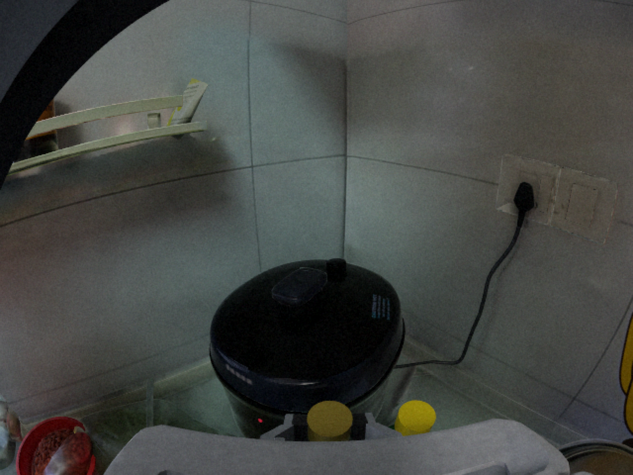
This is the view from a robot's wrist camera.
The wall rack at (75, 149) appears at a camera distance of 0.232 m.
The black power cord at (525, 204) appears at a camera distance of 0.331 m.
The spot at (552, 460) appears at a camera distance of 0.064 m.
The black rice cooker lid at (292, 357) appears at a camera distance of 0.311 m.
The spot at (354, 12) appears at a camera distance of 0.484 m.
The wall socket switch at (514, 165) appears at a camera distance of 0.347 m.
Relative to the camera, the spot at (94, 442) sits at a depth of 0.290 m.
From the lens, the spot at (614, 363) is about 0.253 m away.
